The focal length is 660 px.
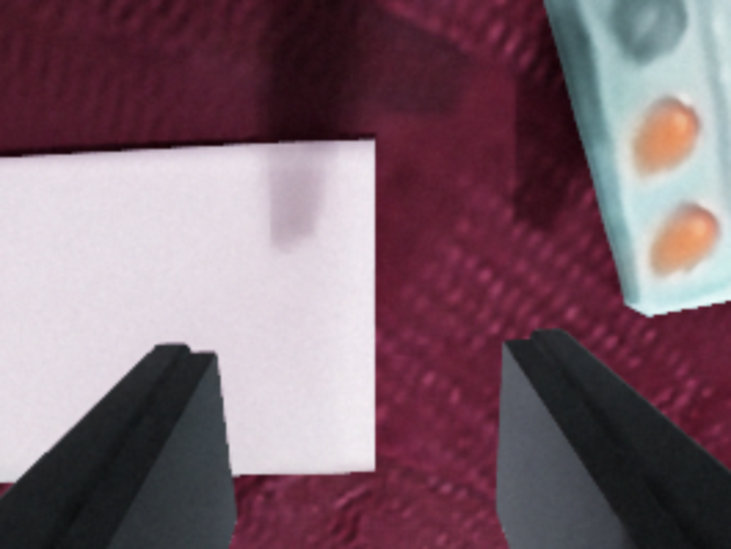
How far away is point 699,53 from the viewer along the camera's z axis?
0.104m

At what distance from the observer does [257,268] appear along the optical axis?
0.111 meters

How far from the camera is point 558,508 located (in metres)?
0.052

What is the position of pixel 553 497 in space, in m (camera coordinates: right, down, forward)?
(0.016, 0.019, 0.054)

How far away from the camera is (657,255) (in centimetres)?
11.0

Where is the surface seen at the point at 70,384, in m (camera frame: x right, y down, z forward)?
(-0.053, 0.021, 0.116)

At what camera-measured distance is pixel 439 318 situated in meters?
0.116

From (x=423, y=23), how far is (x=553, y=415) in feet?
0.233

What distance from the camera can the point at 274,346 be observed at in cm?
11.5

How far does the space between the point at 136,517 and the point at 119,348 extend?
76 millimetres

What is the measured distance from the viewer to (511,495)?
0.069m

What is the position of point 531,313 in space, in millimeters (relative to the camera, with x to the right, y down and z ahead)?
(29, 8, 116)

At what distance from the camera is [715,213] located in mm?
109

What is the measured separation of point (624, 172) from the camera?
0.107 metres
